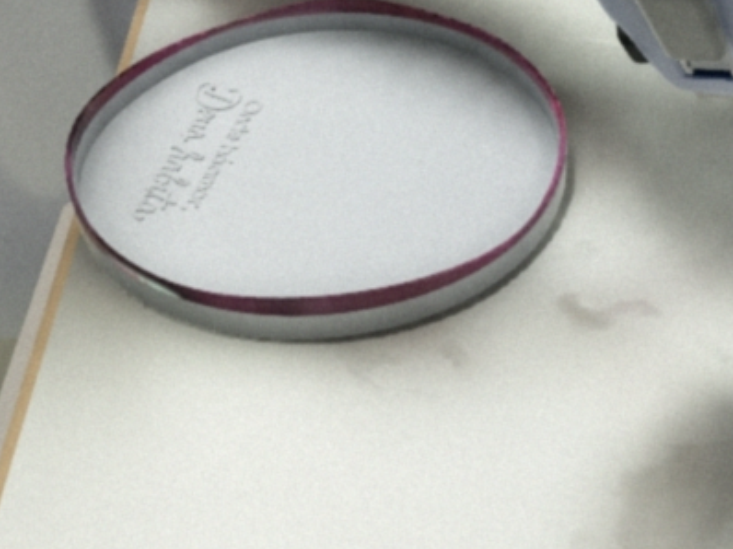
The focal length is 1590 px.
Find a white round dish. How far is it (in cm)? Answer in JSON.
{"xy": [232, 128], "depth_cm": 58.4}
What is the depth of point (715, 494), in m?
0.463
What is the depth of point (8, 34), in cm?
133.3
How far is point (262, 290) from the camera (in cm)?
52.2
